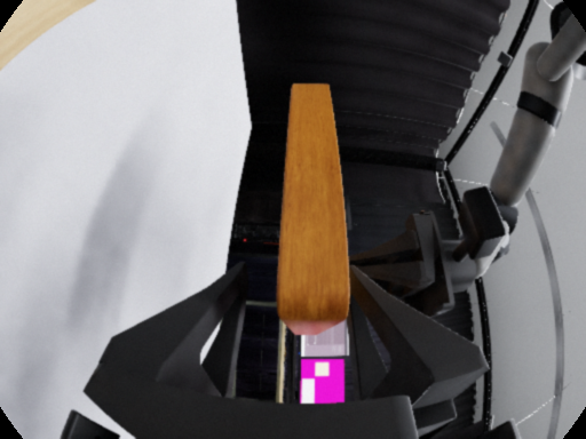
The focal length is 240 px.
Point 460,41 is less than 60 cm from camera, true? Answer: No
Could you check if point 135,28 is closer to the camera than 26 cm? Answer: Yes
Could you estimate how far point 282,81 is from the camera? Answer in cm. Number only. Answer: 136.9
